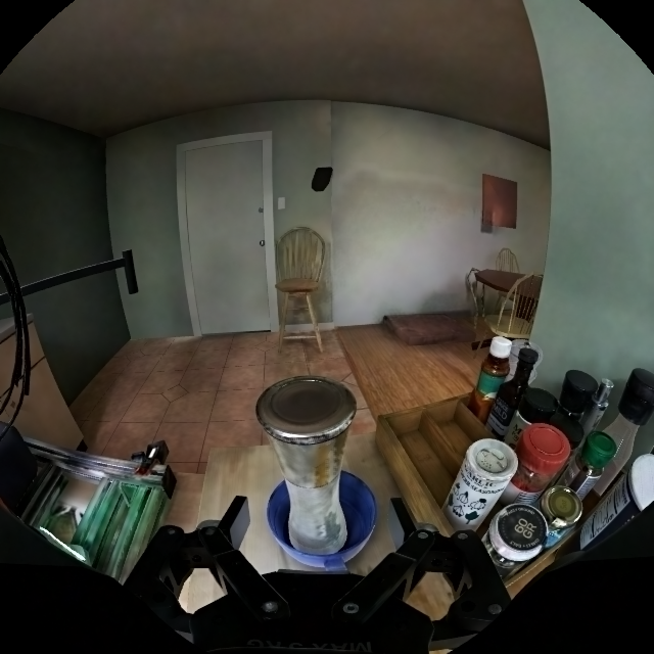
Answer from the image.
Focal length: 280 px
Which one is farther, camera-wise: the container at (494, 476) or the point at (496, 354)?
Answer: The point at (496, 354).
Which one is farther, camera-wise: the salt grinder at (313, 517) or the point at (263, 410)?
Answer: The salt grinder at (313, 517).
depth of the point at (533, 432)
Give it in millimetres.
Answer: 208 millimetres.
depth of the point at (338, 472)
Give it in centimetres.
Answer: 18.8 centimetres.
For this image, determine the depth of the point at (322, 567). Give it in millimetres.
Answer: 212 millimetres.
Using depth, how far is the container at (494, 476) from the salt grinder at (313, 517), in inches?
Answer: 6.0 inches.
